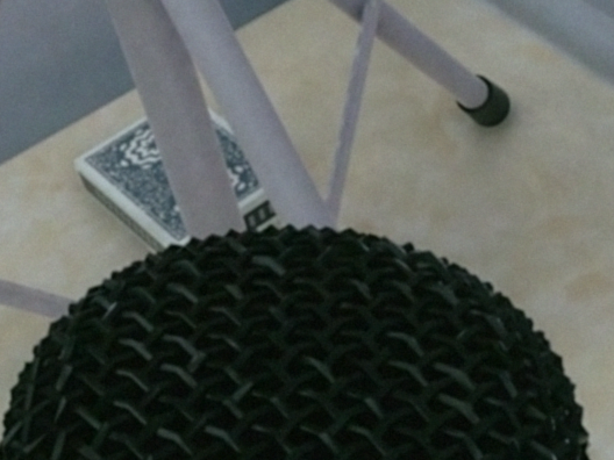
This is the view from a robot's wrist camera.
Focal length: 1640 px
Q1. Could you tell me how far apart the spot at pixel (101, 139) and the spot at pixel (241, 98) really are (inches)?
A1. About 14.2 in apart.

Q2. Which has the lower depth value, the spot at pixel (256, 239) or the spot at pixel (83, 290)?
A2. the spot at pixel (256, 239)

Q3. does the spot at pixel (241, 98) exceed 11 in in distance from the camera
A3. yes

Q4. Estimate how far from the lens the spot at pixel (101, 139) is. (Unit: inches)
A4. Depth: 31.3 in.

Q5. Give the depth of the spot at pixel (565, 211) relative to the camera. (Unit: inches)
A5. 27.4 in from the camera.

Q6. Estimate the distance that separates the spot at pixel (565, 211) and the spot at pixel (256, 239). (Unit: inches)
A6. Estimated: 23.1 in.

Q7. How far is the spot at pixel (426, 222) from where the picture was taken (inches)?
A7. Maybe 27.9 in.

